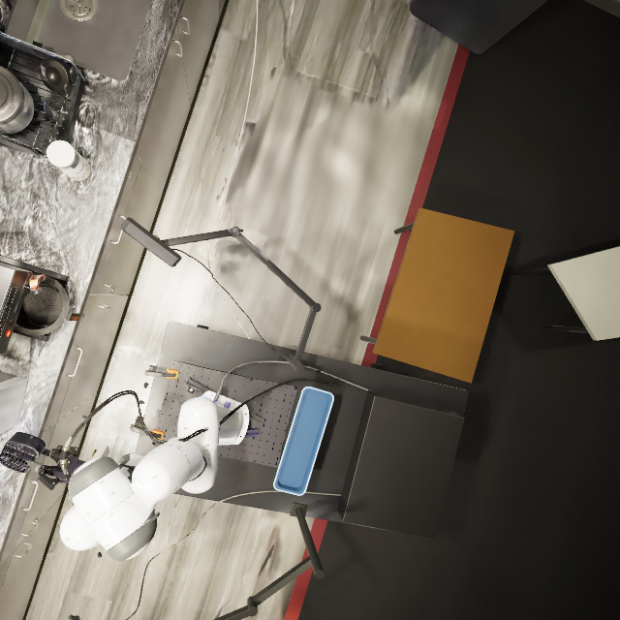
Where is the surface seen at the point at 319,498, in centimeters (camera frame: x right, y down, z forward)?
(3.4, 69.6, 178.5)

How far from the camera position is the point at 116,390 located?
2.368 metres

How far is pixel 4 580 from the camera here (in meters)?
1.750

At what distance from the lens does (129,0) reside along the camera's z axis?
172.0 centimetres

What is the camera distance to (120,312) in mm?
2292

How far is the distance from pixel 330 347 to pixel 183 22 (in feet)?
5.198

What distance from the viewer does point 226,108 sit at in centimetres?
244.5

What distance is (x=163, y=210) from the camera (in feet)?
7.862

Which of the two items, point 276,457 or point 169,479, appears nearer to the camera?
point 169,479

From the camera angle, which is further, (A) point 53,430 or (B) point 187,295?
(B) point 187,295

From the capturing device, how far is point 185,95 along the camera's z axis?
219.5 cm

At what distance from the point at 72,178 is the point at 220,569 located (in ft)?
6.553

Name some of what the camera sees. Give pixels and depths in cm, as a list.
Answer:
- white container (60,149): 138.7 cm
- cupboard (28,553): 199.0 cm

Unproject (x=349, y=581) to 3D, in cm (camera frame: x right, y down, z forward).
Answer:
(21.1, 145.8, 259.3)

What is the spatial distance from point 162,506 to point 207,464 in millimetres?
1387

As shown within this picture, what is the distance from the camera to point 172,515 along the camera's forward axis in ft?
7.950

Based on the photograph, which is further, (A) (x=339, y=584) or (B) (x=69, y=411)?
(A) (x=339, y=584)

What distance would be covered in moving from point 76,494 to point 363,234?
6.355 feet
